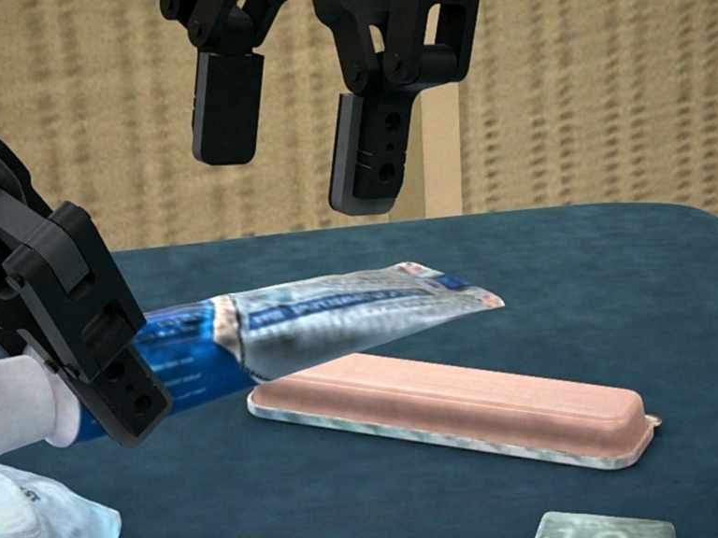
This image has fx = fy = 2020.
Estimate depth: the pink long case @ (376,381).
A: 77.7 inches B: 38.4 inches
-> B
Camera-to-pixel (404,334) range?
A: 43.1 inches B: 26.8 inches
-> B
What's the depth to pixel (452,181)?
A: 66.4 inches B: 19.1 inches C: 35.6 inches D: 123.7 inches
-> A
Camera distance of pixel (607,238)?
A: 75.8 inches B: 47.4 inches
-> B
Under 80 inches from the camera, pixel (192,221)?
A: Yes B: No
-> A
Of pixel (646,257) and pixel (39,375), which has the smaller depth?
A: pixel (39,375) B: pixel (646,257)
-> A
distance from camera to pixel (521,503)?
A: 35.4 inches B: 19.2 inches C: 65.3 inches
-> A
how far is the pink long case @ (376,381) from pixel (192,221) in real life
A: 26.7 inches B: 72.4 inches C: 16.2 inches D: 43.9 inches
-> A
